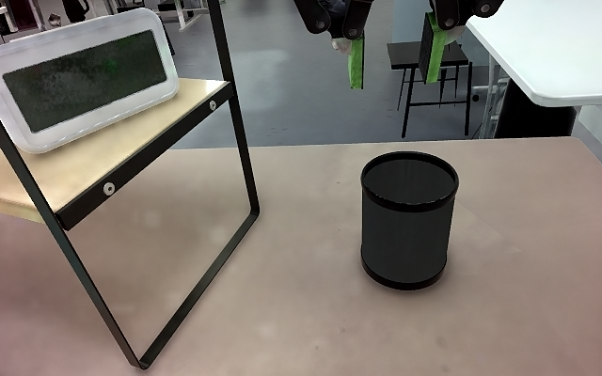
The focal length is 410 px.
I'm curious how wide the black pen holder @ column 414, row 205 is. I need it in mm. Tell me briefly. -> Something like 73 millimeters.
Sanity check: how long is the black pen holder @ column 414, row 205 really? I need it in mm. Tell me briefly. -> Approximately 124 millimeters.
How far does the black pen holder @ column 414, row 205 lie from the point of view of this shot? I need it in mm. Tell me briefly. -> I'd say 313 millimeters.
